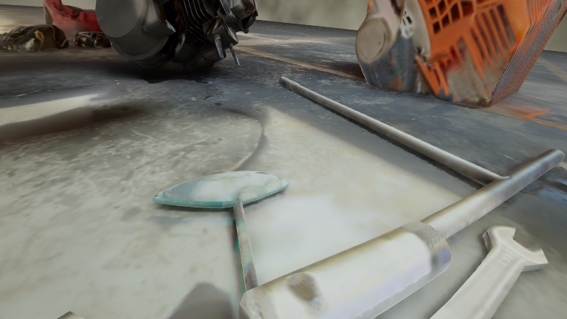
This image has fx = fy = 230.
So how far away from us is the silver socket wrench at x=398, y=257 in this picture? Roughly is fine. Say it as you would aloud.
Nine centimetres.
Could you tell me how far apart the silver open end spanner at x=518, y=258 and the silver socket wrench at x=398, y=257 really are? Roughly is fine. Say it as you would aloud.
Eight centimetres.
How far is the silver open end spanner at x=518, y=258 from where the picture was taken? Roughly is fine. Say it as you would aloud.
Eleven centimetres.
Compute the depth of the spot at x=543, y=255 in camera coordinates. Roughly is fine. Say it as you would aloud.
Twelve centimetres.
